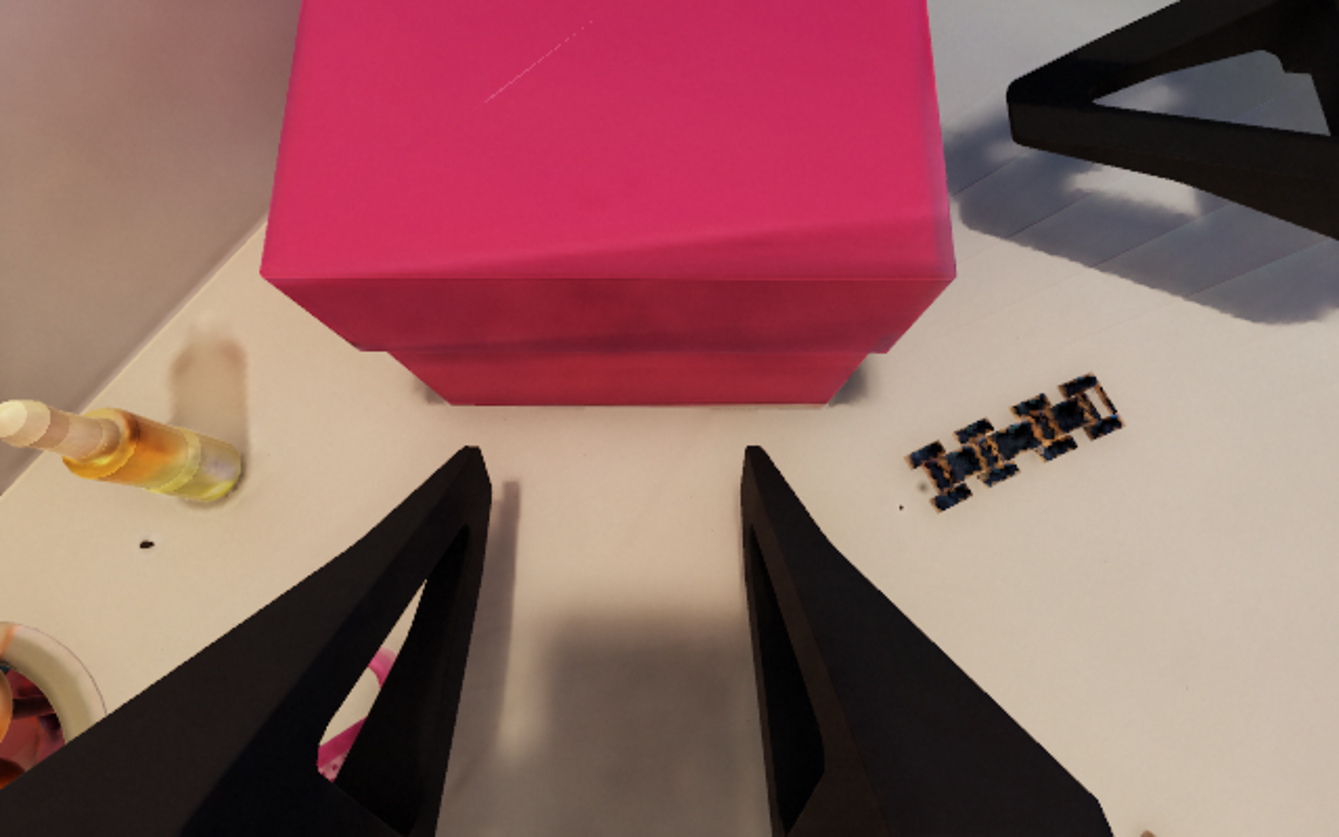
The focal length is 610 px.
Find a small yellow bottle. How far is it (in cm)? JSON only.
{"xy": [143, 457], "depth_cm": 12.7}
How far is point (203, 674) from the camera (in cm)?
6.4
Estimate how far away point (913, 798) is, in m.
0.052
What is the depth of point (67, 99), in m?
0.123
